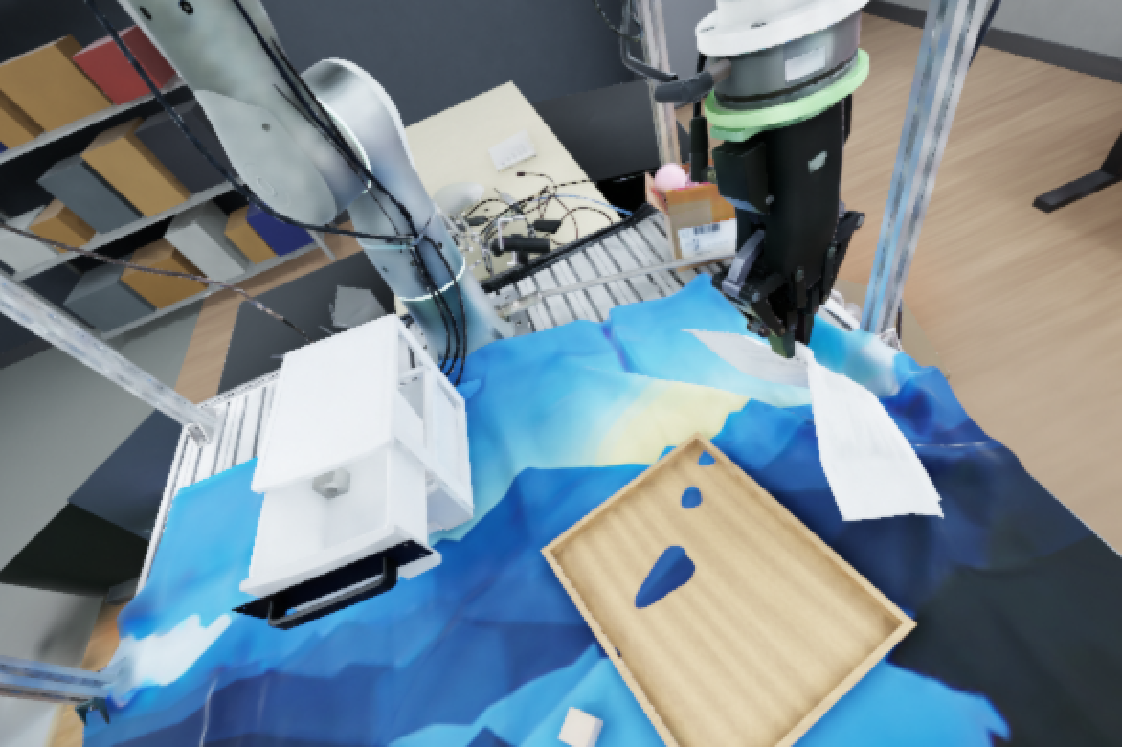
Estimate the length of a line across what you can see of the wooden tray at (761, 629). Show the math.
Real span ≈ 24.4 cm
Opposite edges: (635, 678), (792, 528)
Span in pixels = sqrt((792 - 635)^2 + (678 - 528)^2) = 217 px
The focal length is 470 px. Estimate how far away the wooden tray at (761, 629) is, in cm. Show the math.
Distance from the camera = focal length * real span / span in pixels = 470 * 24.4 / 217 = 52.8 cm
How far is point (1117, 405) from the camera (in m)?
1.310
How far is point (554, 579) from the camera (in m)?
0.597
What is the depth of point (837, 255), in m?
0.367
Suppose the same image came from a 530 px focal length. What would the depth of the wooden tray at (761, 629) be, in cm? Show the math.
Distance from the camera = focal length * real span / span in pixels = 530 * 24.4 / 217 = 59.6 cm
